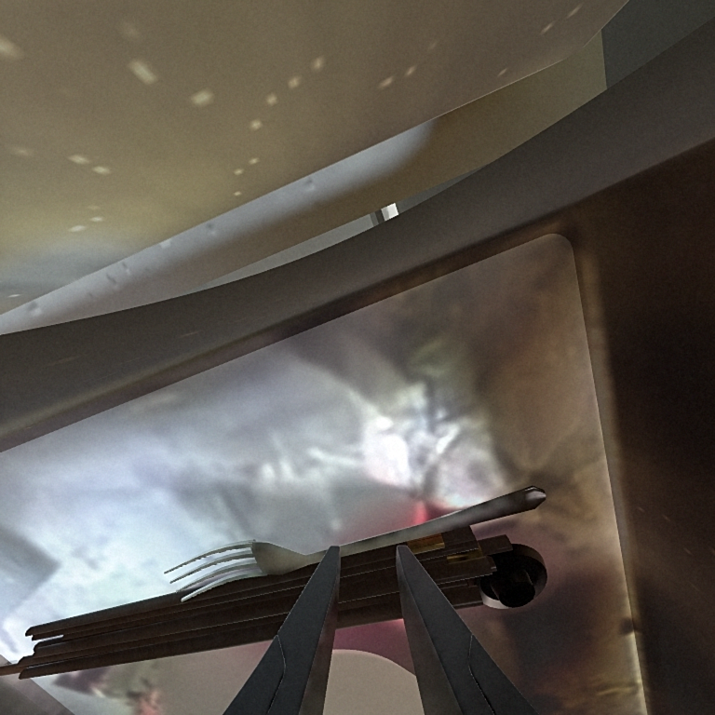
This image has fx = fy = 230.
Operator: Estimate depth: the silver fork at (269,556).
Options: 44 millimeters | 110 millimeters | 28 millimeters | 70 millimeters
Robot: 110 millimeters
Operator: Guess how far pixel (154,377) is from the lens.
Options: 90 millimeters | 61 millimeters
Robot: 90 millimeters
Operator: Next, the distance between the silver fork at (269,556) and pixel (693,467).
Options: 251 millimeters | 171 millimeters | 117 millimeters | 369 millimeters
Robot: 171 millimeters
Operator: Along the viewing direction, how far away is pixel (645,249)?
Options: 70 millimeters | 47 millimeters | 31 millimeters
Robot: 70 millimeters
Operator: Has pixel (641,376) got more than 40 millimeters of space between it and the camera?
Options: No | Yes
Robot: Yes
